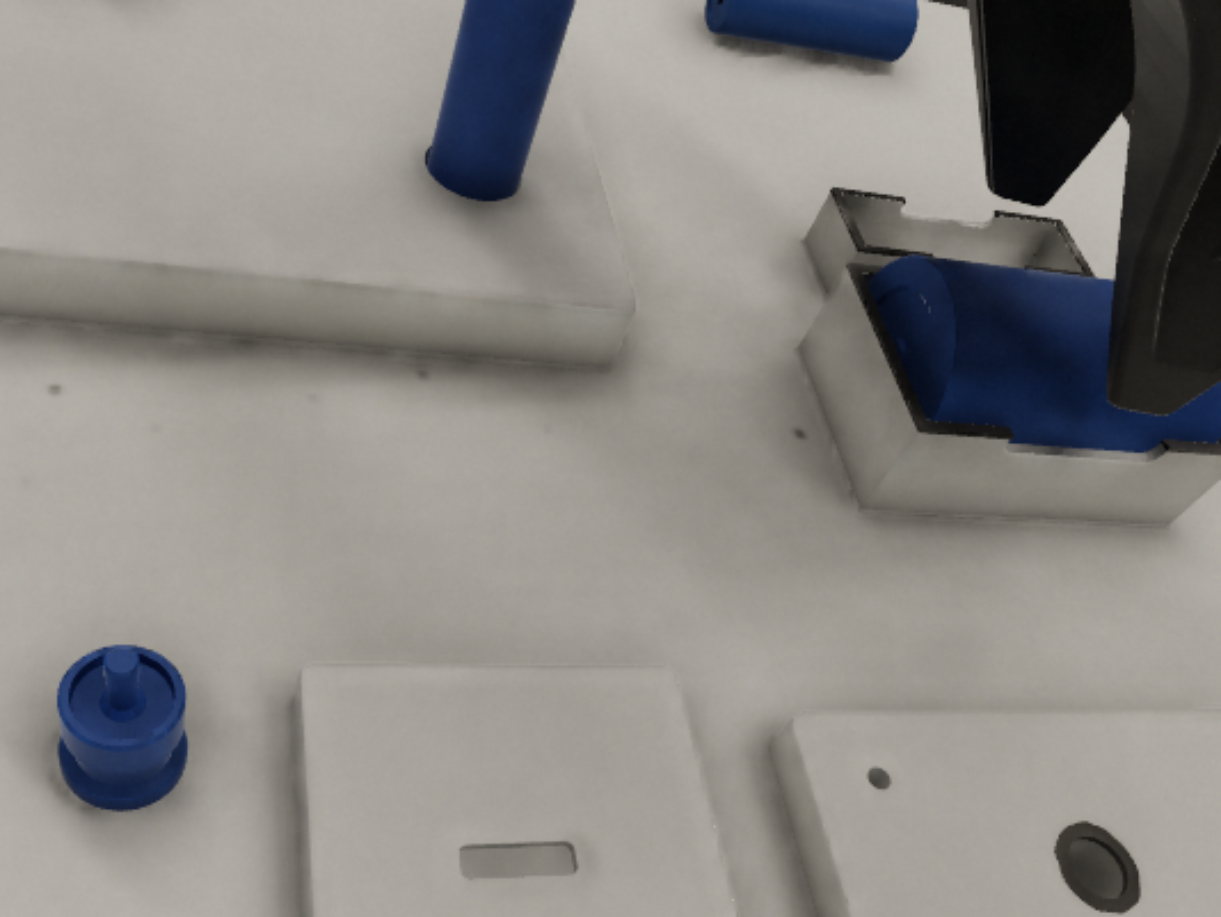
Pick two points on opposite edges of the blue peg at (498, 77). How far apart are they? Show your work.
True size: about 1.6 cm
Endpoints: (450, 63), (548, 92)
Size in the image = sqrt((548 - 450)^2 + (92 - 63)^2) = 102 px
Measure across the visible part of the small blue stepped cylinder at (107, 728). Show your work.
True size: about 1.3 cm
Endpoints: (59, 728), (185, 728)
Size in the image = 185 - 59 = 126 px
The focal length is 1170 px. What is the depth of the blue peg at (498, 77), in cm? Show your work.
Depth = focal length * true size / size in the image = 1170 * 1.6 / 102 = 18.4 cm
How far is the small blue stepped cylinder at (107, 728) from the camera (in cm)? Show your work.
Depth = focal length * true size / size in the image = 1170 * 1.3 / 126 = 12.1 cm
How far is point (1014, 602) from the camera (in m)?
0.19
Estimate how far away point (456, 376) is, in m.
0.19
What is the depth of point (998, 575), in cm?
19.7
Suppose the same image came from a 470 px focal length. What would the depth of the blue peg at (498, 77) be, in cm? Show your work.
Depth = focal length * true size / size in the image = 470 * 1.6 / 102 = 7.4 cm
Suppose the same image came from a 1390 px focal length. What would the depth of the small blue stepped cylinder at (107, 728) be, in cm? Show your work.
Depth = focal length * true size / size in the image = 1390 * 1.3 / 126 = 14.3 cm
